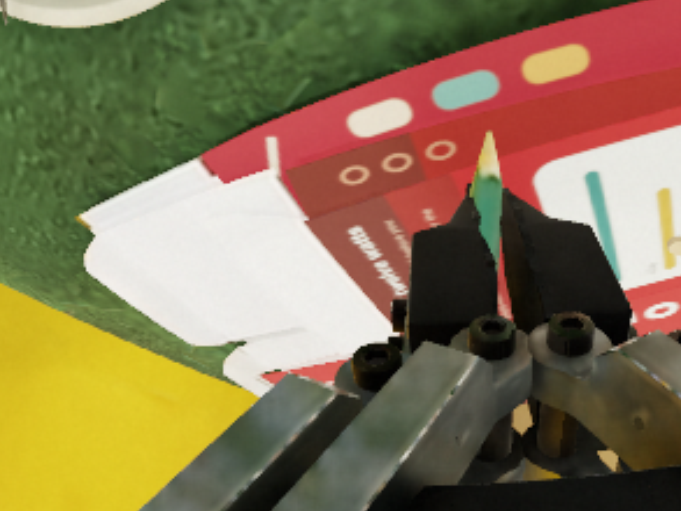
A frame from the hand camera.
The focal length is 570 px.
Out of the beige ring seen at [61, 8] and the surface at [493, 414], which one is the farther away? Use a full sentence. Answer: Of the beige ring seen at [61, 8] and the surface at [493, 414], the one with the larger depth is the beige ring seen at [61, 8].
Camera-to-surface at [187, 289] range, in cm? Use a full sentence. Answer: The distance between the lens and the surface at [187, 289] is 17.8 centimeters.
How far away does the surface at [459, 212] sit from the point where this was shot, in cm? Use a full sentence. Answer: The image puts the surface at [459, 212] at a depth of 10.3 centimeters.
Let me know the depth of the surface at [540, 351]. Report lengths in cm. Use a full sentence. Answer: In this image, the depth of the surface at [540, 351] is roughly 6.0 centimeters.
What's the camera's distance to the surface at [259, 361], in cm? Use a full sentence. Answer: The surface at [259, 361] appears at a camera distance of 21.4 centimeters.
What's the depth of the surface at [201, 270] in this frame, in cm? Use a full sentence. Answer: The camera is separated from the surface at [201, 270] by 16.9 centimeters.
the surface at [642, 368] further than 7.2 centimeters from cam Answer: no
